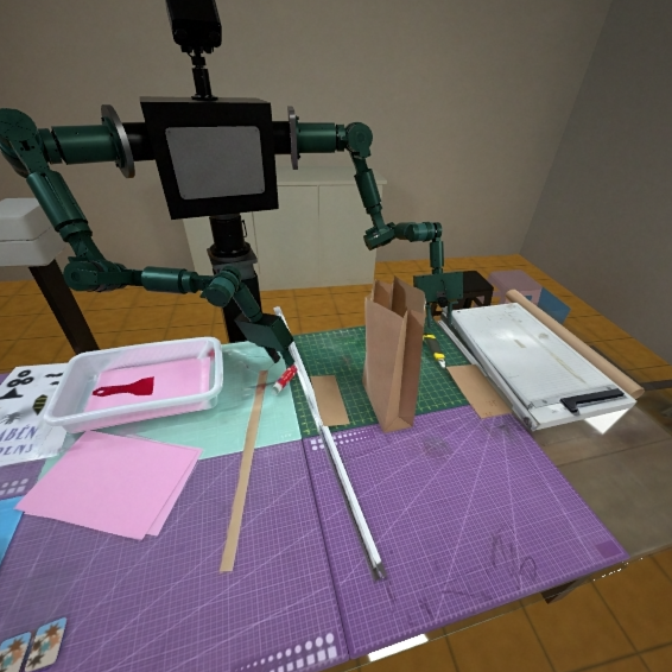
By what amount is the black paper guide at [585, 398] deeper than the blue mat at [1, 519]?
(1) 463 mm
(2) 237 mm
2
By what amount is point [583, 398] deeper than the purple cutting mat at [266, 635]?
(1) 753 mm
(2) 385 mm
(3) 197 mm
2
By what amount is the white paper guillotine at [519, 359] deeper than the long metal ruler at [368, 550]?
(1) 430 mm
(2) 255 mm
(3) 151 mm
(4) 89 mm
1
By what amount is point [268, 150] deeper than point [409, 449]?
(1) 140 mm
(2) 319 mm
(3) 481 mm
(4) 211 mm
1
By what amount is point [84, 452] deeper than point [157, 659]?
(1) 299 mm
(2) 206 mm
1
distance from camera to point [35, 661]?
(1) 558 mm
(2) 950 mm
1
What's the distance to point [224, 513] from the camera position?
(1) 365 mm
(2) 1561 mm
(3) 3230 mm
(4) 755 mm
4
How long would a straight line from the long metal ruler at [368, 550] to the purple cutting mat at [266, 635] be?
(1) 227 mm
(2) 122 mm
1
